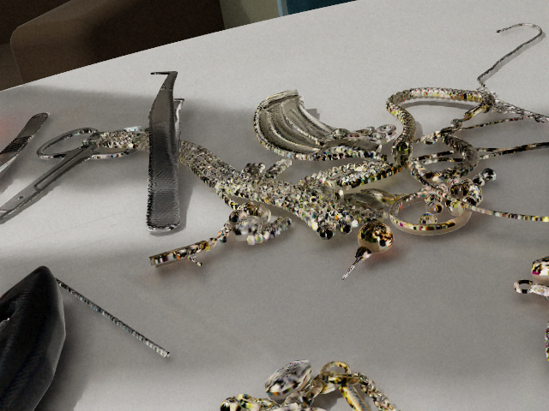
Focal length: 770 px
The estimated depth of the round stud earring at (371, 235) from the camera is 0.183 m.
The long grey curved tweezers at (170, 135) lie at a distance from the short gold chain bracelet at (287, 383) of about 0.139 m.
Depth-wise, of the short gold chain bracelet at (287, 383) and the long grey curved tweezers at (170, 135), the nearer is the short gold chain bracelet.
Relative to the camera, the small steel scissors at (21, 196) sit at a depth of 0.256 m.
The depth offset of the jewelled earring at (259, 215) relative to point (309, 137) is -0.060 m.
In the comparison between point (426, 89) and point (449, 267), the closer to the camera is point (449, 267).
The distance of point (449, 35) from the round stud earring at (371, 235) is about 0.199 m.
